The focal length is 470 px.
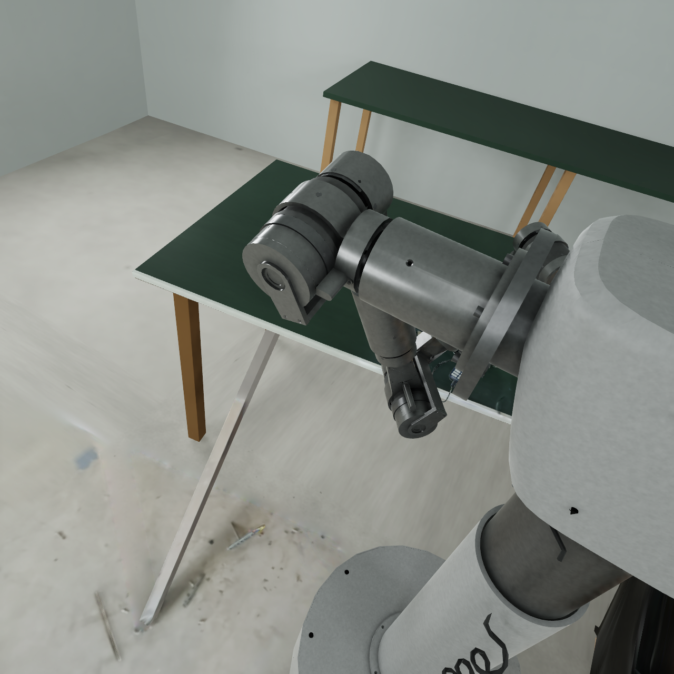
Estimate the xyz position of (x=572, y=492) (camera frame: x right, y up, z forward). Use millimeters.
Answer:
(199, -131, 396)

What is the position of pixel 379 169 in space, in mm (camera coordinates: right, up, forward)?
(47, 184, 514)

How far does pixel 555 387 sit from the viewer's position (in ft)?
1.165

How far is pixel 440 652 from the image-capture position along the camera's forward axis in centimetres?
75.4

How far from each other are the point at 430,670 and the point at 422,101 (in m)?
2.348

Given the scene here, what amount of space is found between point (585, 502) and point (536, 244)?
0.725ft

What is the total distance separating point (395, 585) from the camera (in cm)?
115.0

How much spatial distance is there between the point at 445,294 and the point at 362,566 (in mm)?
968

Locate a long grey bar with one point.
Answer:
(271,339)

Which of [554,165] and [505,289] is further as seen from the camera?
[554,165]

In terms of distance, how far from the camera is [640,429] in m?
0.328

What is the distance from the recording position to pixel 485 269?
42.2 cm

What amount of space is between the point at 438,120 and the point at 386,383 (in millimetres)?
1784

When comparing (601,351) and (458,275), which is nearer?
(601,351)

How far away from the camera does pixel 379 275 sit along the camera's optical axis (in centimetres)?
44.3

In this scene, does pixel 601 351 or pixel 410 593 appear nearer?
pixel 601 351

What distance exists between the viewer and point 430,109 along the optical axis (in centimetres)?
227.9

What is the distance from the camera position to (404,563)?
1.192 m
